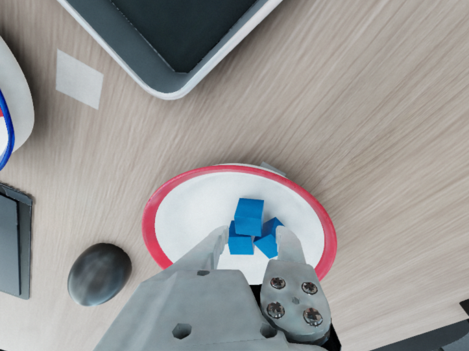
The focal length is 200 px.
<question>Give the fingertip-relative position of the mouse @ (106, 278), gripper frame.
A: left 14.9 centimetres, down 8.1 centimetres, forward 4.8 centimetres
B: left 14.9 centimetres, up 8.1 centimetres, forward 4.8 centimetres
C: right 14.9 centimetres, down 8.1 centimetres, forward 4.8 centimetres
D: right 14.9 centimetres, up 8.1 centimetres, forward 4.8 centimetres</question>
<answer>A</answer>
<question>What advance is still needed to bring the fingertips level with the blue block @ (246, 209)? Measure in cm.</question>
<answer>0.9 centimetres</answer>
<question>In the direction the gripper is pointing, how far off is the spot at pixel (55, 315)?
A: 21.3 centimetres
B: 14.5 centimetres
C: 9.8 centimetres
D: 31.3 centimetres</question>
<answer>B</answer>
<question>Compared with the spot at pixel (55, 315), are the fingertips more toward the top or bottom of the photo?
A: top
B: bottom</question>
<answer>A</answer>
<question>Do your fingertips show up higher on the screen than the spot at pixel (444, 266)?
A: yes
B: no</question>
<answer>A</answer>
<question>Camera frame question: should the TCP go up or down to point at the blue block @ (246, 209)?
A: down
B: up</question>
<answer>B</answer>
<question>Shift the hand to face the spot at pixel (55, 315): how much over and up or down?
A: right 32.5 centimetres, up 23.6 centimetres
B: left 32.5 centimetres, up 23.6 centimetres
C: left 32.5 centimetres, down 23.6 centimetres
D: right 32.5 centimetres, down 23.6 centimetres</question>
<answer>C</answer>
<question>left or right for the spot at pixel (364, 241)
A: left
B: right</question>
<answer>B</answer>
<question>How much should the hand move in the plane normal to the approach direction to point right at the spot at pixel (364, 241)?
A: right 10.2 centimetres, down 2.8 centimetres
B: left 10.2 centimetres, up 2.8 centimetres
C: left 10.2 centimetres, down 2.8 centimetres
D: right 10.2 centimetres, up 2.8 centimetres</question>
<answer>A</answer>
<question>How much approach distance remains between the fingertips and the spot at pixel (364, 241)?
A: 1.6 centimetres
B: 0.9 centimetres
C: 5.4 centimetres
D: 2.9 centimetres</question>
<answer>D</answer>
